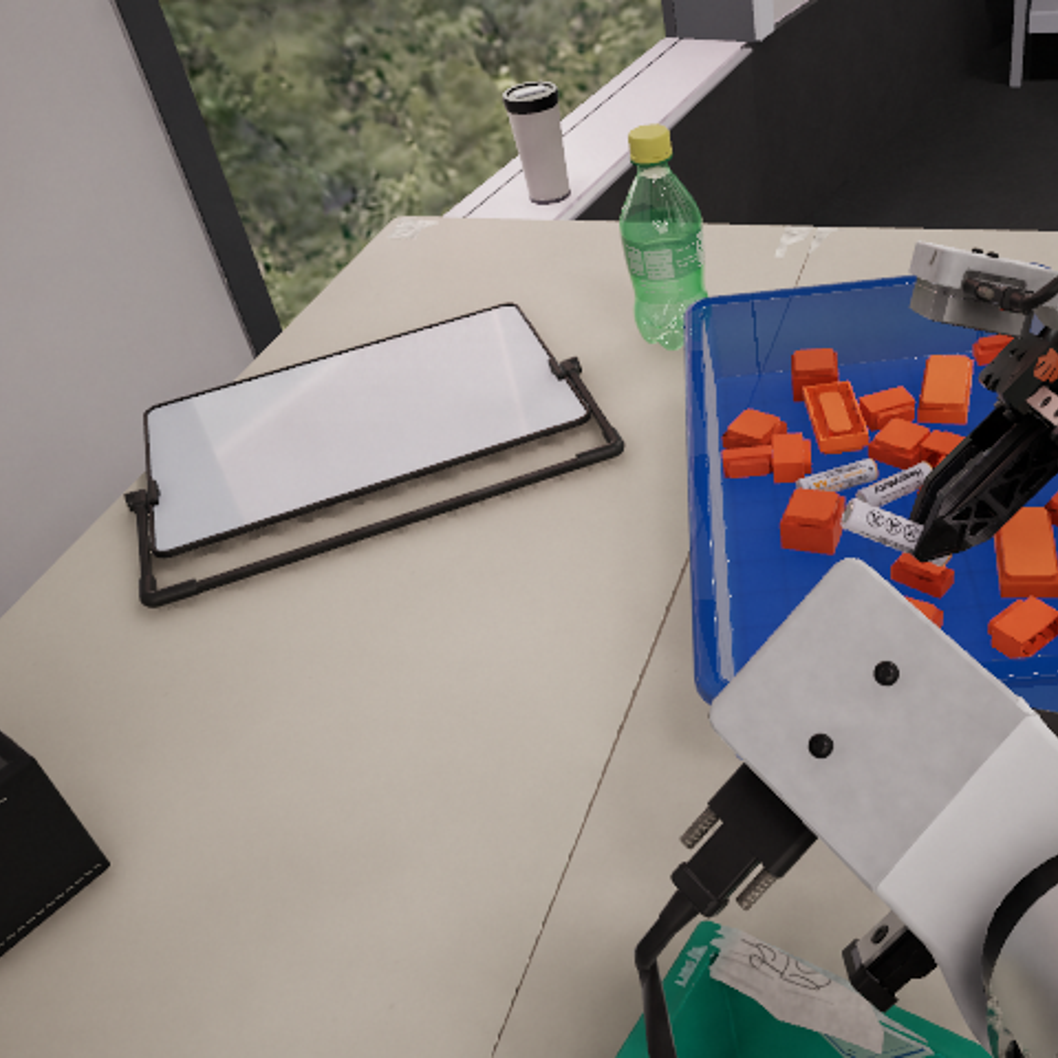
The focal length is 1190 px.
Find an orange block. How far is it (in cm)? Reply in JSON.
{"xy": [823, 525], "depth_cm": 67.5}
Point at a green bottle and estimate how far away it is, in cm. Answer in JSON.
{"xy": [677, 270], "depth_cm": 83.6}
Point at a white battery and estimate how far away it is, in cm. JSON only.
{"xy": [900, 530], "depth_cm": 51.2}
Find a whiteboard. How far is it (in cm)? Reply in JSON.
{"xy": [422, 380], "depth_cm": 88.0}
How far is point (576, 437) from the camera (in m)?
0.812
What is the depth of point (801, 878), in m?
0.526
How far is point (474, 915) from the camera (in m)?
0.530
